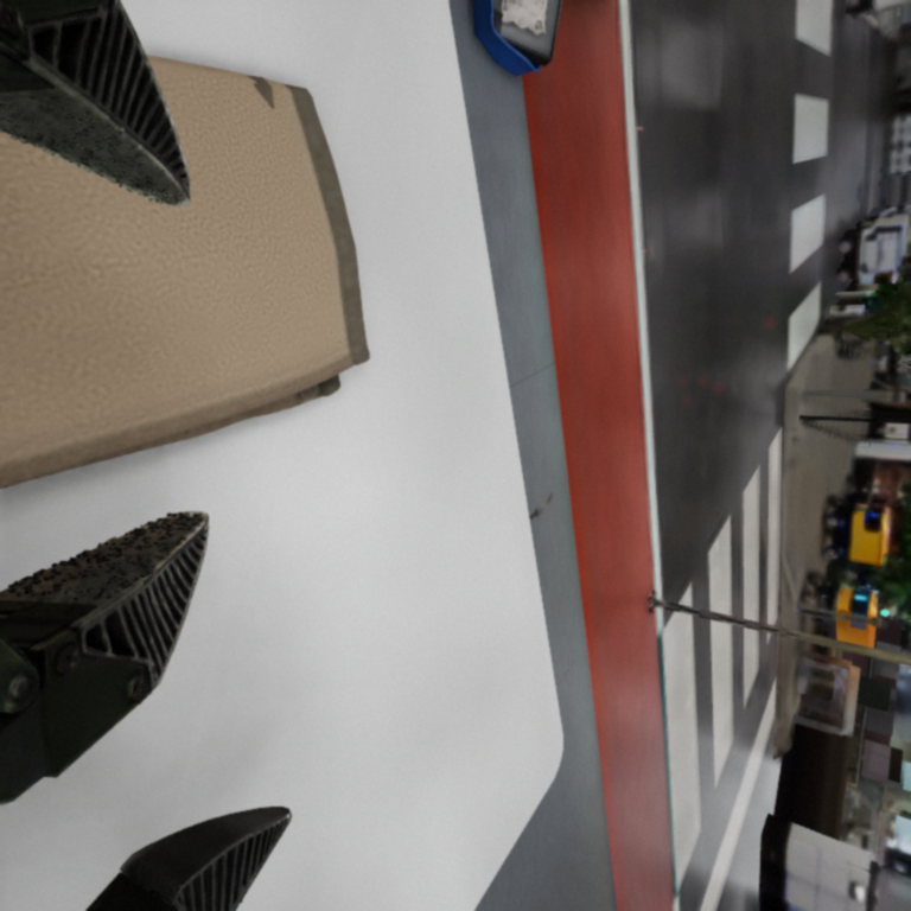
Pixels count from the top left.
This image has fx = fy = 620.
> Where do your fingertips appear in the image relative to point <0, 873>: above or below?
The fingertips appear above point <0, 873> in the image.
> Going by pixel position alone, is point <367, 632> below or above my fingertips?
In the image, point <367, 632> is below the fingertips.
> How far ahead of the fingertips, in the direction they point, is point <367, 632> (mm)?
Something like 218 millimeters.
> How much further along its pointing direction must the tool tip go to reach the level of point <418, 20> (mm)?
266 millimeters or so.
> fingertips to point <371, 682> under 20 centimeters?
no
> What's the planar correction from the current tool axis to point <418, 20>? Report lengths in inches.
Move 1.1 inches to the right and 9.1 inches up.
